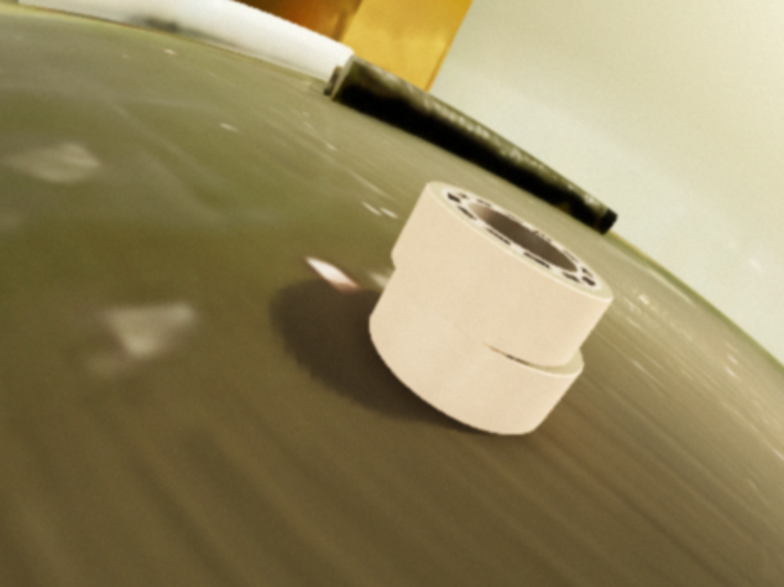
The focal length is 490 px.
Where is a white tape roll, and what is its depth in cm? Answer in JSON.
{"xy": [529, 317], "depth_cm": 7.6}
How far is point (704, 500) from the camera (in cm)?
10.2
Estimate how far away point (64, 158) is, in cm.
10.1
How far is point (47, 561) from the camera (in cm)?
3.4
